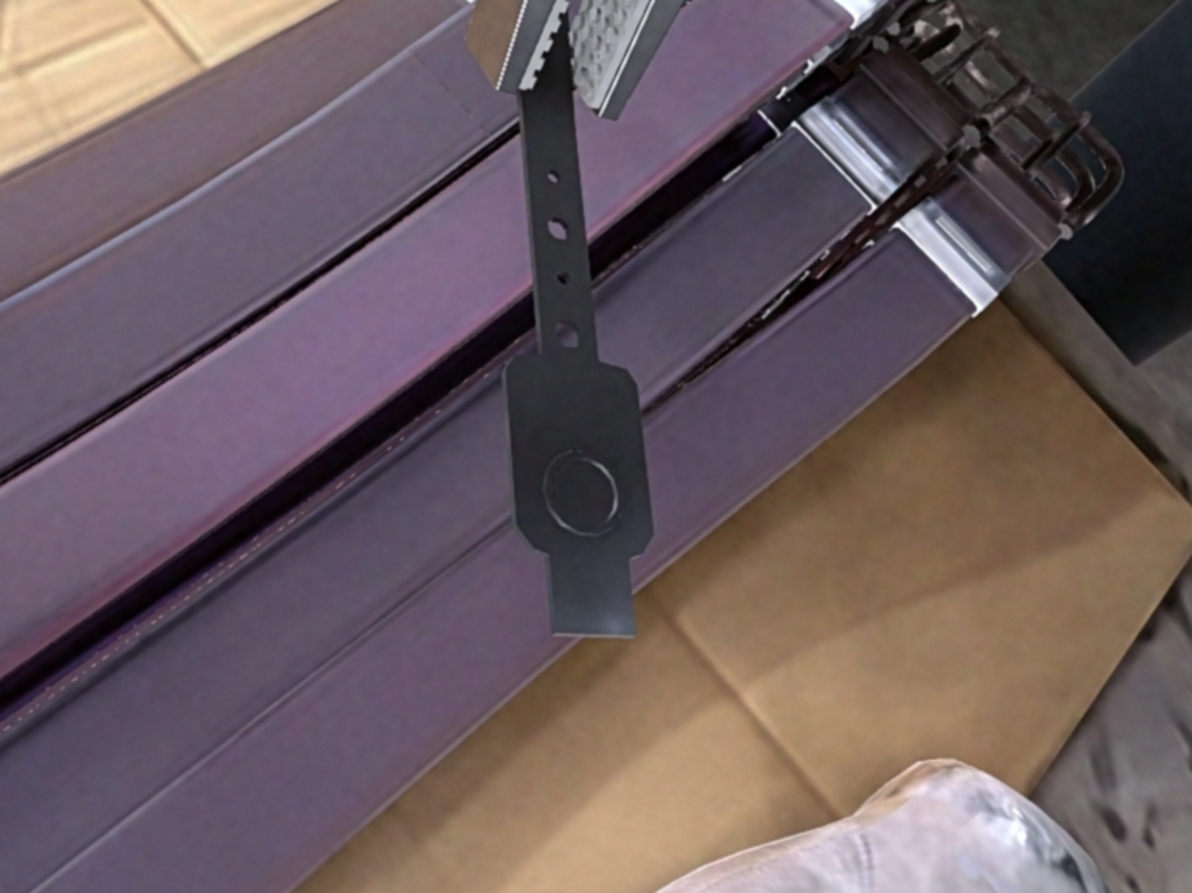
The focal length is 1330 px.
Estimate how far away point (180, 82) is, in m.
0.407
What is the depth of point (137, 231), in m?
0.321
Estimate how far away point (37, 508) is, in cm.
28.6
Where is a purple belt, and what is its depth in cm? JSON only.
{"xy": [113, 479], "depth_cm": 29.3}
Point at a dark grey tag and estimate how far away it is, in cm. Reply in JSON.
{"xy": [553, 395], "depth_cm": 24.7}
